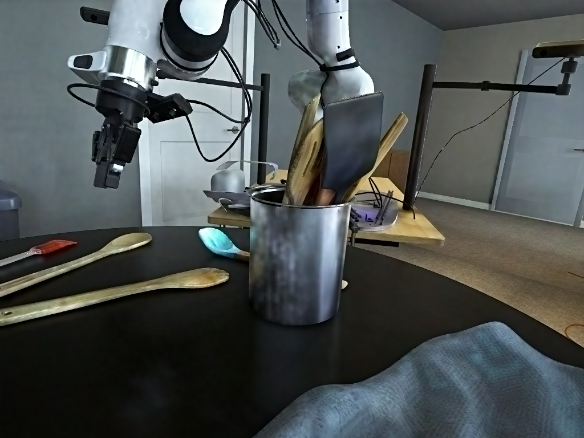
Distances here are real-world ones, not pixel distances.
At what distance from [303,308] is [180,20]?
45.9 centimetres

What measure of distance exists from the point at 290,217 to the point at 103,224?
7.534 ft

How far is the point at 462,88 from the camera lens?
44.02 inches

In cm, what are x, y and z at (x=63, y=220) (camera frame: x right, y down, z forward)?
(-139.1, 0.9, 216.9)

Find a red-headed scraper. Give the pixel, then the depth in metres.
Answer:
[34,250], 0.614 metres

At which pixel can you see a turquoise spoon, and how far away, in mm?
(225, 249), 691 mm

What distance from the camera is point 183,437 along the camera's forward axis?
0.28 m

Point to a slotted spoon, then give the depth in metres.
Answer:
(300, 172), 0.361 metres

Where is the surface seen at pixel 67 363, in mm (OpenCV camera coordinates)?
(-226, 146, 359)

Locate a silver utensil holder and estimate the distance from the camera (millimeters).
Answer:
(296, 293), 436 millimeters

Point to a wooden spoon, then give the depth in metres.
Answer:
[129,243], 0.690 metres

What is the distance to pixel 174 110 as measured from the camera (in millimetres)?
645

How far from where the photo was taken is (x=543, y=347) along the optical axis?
1.451ft

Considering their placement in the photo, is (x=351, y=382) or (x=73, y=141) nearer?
(x=351, y=382)

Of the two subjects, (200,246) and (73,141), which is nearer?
(200,246)

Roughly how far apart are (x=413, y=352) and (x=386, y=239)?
605 millimetres

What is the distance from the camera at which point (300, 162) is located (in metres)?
0.34

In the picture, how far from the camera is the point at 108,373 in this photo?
350 mm

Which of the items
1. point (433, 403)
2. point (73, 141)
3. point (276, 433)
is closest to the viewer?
point (276, 433)

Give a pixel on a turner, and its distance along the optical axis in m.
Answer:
(348,136), 0.356 m

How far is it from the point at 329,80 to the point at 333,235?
66.2cm

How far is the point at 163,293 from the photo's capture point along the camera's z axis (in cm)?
51.2

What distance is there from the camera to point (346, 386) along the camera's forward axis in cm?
31.0
